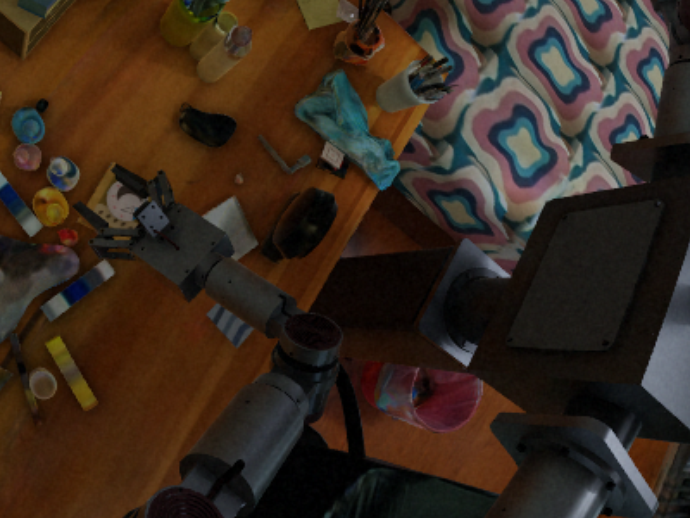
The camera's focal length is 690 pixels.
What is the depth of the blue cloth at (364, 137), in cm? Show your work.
Real size: about 18.9 cm
Edge pixels: (316, 89), (398, 171)
Apparent size = sqrt((398 - 316)^2 + (171 - 89)^2) = 116 px
Distance from the camera = focal length * real size / apparent size = 690 * 18.9 / 116 = 112.4 cm
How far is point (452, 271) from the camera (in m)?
1.054
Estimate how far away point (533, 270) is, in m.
0.895
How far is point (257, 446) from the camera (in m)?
0.544
